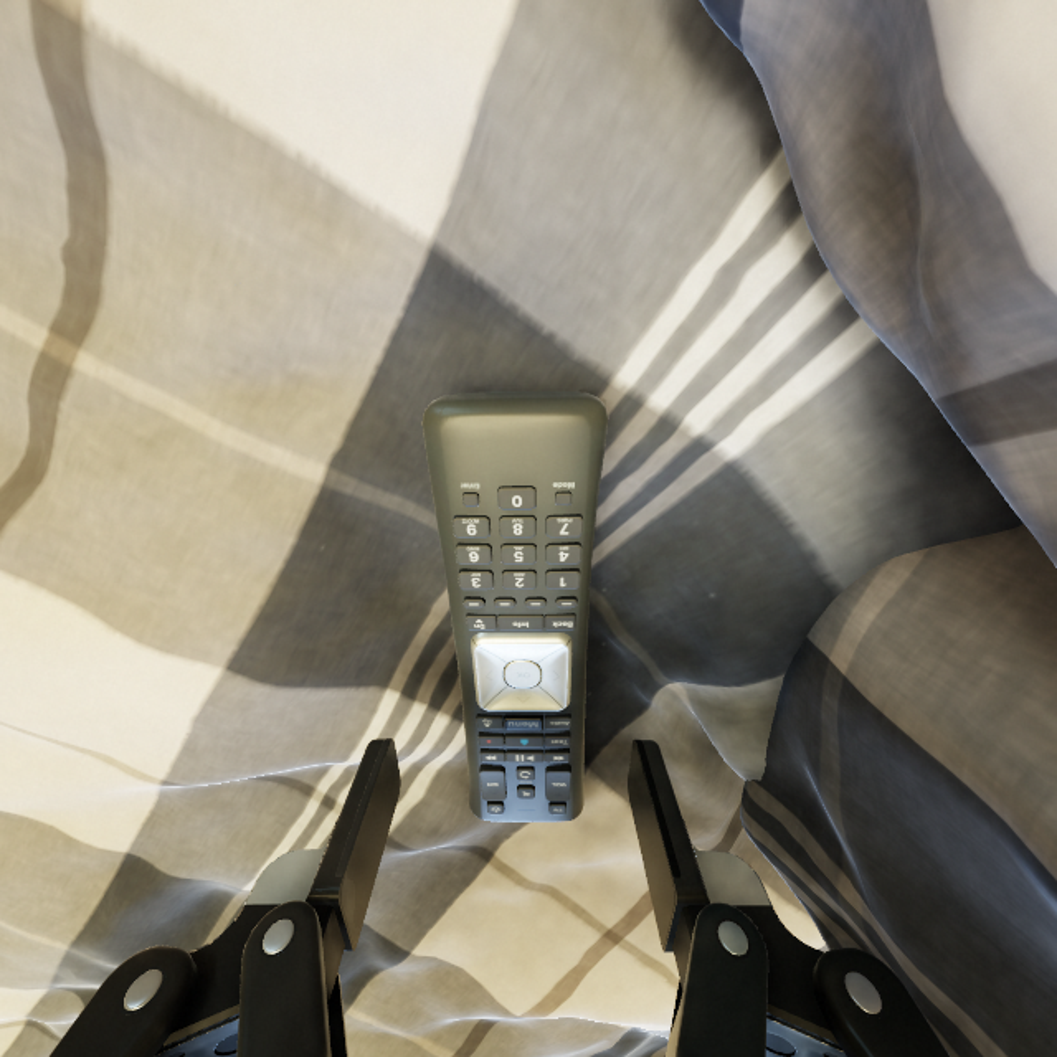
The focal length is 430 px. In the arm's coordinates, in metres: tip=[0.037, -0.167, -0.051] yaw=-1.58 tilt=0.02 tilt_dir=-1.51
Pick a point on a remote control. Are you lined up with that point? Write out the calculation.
Remote control: pixel (517, 687)
Going straight down, the gripper lands at: (515, 683)
Error right in the image ~ 0.000 m
Error up in the image ~ -0.003 m
Image right, in the arm's axes = (cos(yaw), sin(yaw)) = (cos(-1.58), sin(-1.58)) = (-0.009, -1.000)
Image up, in the arm's axes = (-sin(yaw), cos(yaw)) = (1.000, -0.009)
Move = error right * image right + error up * image up = 0.000 * (-0.009, -1.000) + (-0.003) * (1.000, -0.009) = (-0.003, 0.000) m
Target = tip + move = (0.037, -0.167) + (-0.003, 0.000) = (0.034, -0.167) m
Distance to move = sqrt((-0.003)**2 + 0.000**2) = 0.003 m
Lined up (within 0.02 m)? 0.003 < 0.02, so yes
